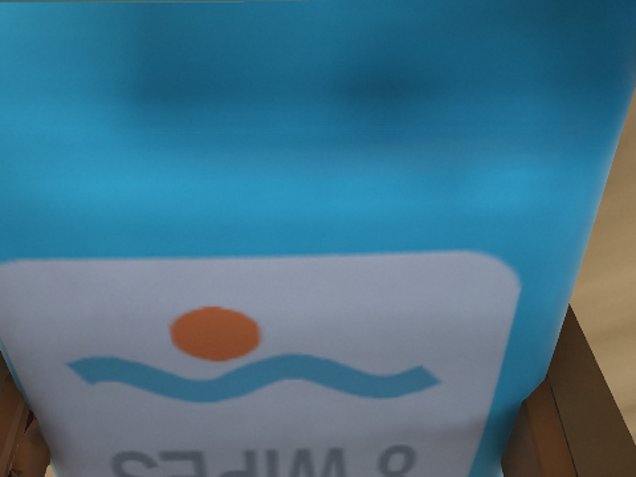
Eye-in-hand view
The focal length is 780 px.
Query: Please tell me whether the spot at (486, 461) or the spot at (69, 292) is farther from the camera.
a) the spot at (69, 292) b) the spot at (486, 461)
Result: b) the spot at (486, 461)
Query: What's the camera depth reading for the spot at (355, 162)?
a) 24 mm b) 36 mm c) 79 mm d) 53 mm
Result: d) 53 mm
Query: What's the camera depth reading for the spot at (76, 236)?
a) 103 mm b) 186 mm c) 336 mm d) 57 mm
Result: d) 57 mm
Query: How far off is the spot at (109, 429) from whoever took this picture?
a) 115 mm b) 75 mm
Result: b) 75 mm
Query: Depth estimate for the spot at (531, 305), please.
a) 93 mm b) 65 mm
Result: b) 65 mm
